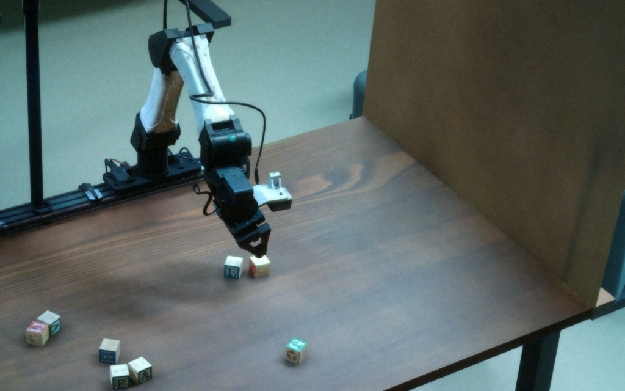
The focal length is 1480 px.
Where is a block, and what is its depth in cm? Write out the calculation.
Pixel: (140, 367)
Edges: (135, 359), (145, 381)
Size in the image = sqrt((145 - 135)**2 + (381 - 359)**2) = 24 px
Physical size ~ 4.1 cm
Depth = focal length * physical size / size in the image = 1480 * 4.1 / 24 = 252.8 cm
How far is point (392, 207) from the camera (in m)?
3.057
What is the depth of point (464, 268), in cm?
289.2
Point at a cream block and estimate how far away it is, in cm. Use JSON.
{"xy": [42, 335], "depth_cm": 261.0}
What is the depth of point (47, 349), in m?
2.616
